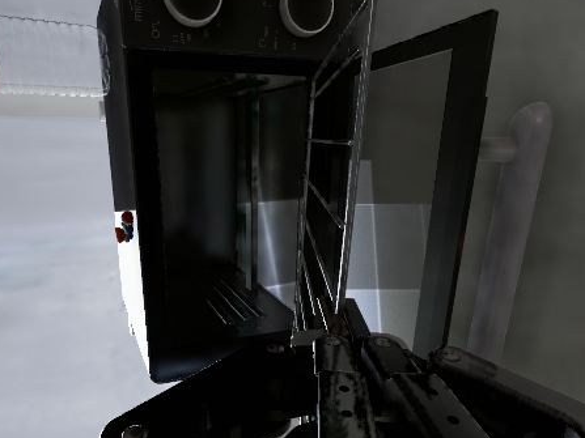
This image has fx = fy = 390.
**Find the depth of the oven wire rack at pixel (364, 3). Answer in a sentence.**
That's 5.3 inches.

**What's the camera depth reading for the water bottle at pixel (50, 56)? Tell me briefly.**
Maybe 13.5 inches.

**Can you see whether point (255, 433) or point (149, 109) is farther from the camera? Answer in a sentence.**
The more distant is point (149, 109).

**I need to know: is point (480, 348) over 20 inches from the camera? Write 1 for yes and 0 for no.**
0

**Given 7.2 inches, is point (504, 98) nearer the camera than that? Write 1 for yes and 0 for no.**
0

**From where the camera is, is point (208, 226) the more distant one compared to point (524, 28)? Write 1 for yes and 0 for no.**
1

